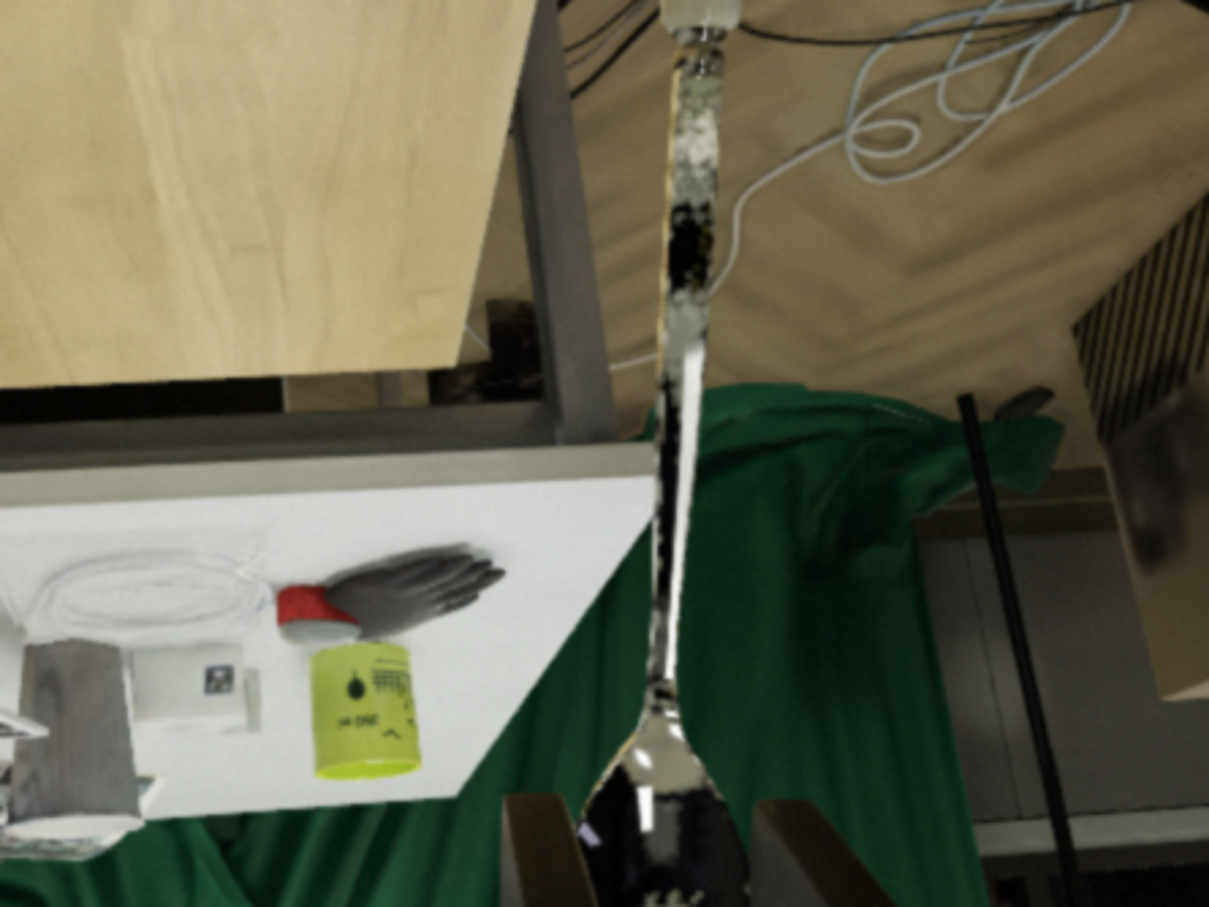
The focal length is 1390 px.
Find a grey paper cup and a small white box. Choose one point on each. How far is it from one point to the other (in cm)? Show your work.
Grey paper cup: at (61, 769), depth ≈ 95.5 cm
Small white box: at (161, 677), depth ≈ 104.7 cm
Gap across the image ≈ 7.7 cm
Depth gap = 104.7 - 95.5 = 9.2 cm
Straight-line distance = sqrt(gap across the image^2 + depth gap^2) = sqrt(7.7^2 + 9.2^2) = 12.0 cm
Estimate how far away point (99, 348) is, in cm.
67.5
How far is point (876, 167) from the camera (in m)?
1.818
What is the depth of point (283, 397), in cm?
167.2
